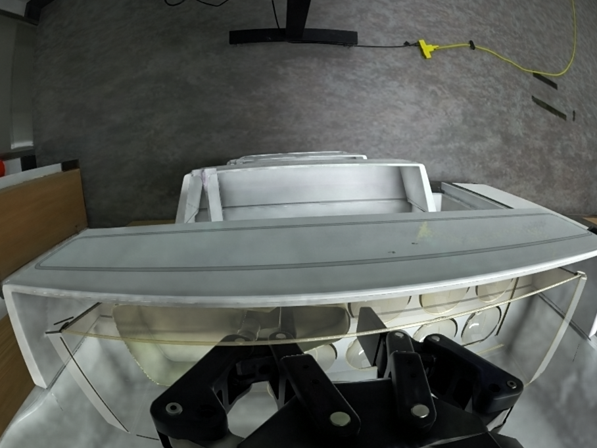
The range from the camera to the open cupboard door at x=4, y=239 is 26.0 inches.
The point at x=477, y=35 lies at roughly 44.4 inches from the camera.
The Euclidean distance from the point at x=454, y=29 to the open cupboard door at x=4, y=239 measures 98.8 inches.
